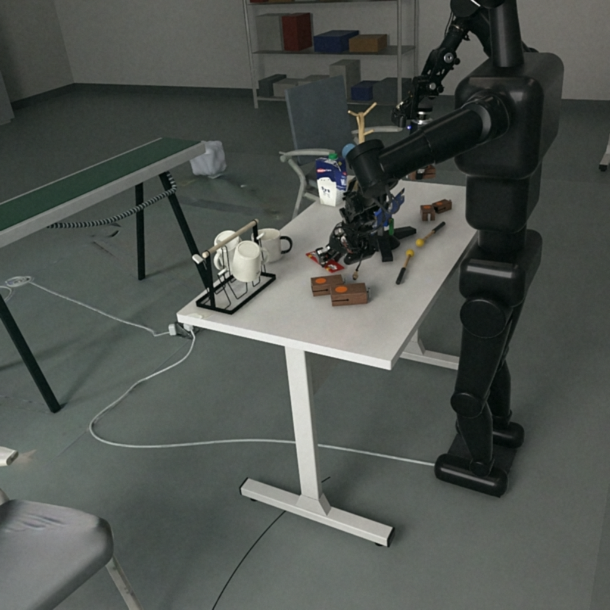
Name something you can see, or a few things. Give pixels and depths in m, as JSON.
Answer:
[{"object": "largest block", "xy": [348, 292], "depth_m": 1.665}, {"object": "white cup", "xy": [250, 254], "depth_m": 1.658}, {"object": "long green-topped table", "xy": [66, 200], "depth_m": 2.608}, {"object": "black wire cup rack", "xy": [198, 258], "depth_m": 1.682}, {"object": "chair", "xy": [323, 103], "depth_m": 3.510}]

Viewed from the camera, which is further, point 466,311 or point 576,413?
point 576,413

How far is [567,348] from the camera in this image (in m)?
2.701

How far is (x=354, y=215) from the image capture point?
1.559m

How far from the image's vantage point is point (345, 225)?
5.522 ft

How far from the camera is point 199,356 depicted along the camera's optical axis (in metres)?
2.864

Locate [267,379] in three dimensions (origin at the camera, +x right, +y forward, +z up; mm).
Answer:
(-155, 2680, -308)

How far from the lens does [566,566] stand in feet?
5.955

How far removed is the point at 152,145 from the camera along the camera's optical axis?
3202mm

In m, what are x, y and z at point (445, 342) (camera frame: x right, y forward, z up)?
(0.610, 2.805, -0.164)

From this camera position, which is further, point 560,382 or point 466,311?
point 560,382

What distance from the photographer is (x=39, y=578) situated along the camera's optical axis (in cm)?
136.1

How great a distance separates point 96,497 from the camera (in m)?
2.184

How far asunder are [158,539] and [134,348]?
1.141 metres

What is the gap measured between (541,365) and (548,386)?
14.0 centimetres

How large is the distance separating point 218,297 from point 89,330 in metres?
1.597

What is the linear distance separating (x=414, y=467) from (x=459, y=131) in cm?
123.9
